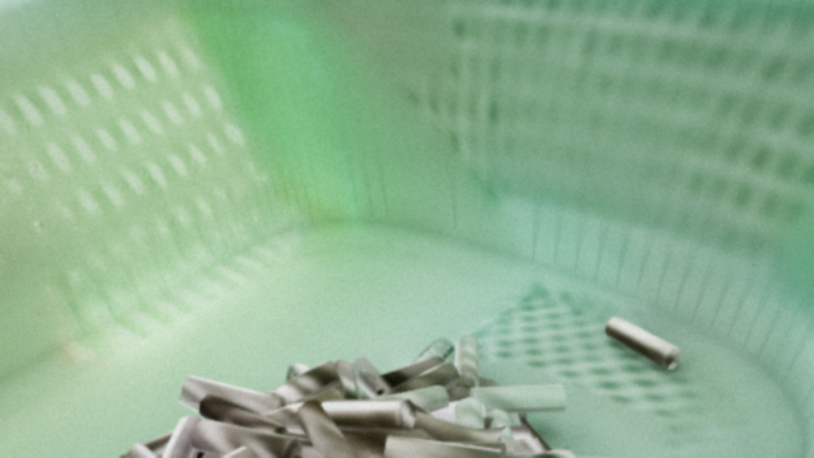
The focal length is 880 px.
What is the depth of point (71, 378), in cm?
20.0
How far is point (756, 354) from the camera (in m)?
0.175
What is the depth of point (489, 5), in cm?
20.9
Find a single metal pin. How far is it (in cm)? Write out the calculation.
Position in the image: (640, 339)
Edges: (606, 324), (678, 361)
Apparent size = √((678 - 606)² + (361 - 324)²) = 81 px
Physical size ≈ 1.8 cm
Depth = focal length · physical size / apparent size = 880 · 1.8 / 81 = 19.6 cm
